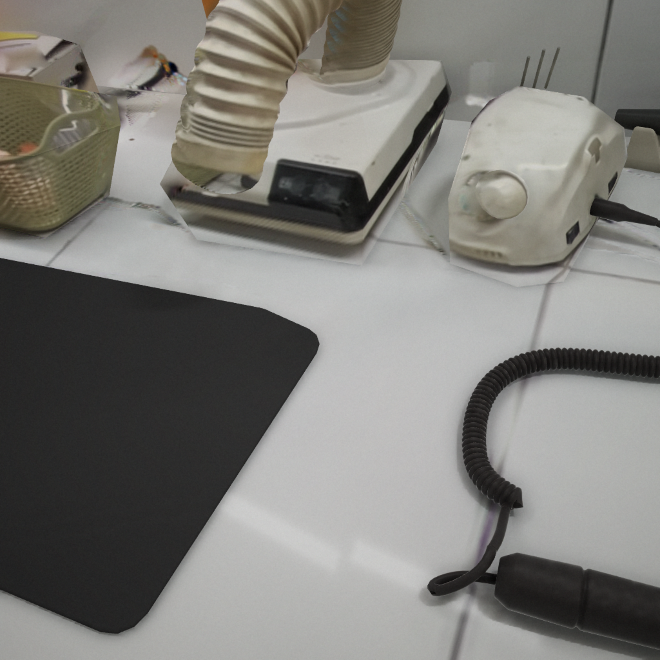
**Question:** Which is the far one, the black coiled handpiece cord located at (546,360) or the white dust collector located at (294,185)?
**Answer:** the white dust collector

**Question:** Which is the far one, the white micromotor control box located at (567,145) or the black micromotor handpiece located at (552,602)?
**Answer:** the white micromotor control box

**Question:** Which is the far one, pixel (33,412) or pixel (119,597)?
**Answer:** pixel (33,412)

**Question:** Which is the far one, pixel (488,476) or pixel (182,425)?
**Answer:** pixel (182,425)

